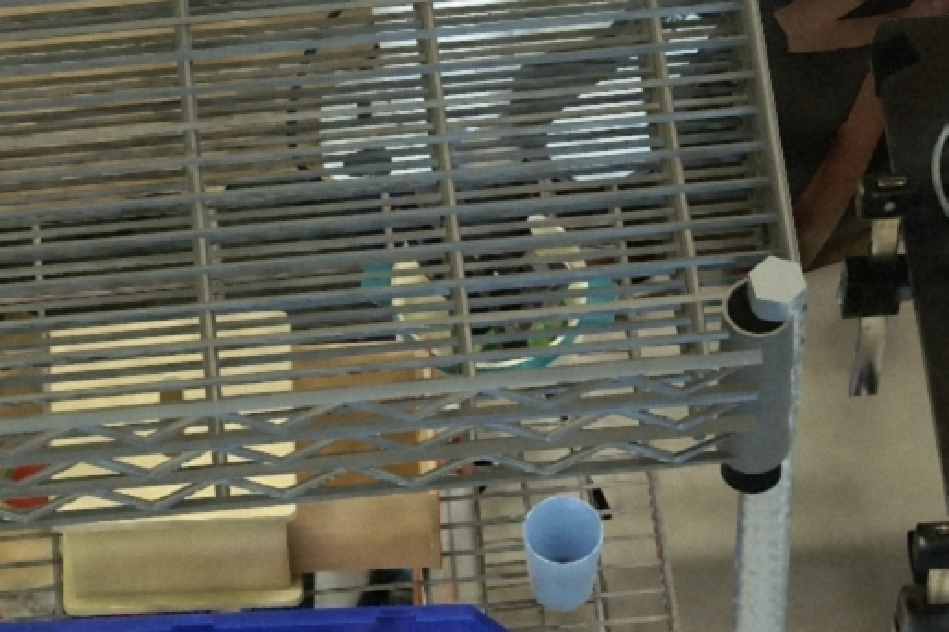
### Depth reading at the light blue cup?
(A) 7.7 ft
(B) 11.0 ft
B

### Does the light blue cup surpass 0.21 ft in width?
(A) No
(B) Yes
A

